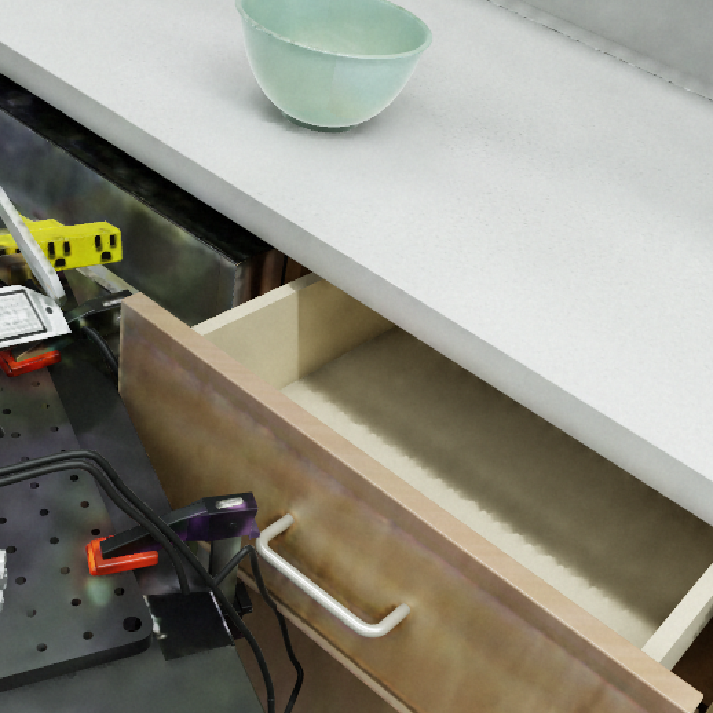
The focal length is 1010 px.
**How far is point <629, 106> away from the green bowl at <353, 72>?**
~39.0 centimeters

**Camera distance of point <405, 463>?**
~81.3 centimeters

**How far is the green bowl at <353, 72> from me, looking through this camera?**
~82.4 centimeters

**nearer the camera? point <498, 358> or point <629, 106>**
point <498, 358>

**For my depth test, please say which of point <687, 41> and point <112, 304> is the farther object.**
point <687, 41>

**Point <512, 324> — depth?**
~70.7 centimeters

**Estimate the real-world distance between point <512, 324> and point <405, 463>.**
~16.7 centimeters

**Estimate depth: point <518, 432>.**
~86.9 centimeters

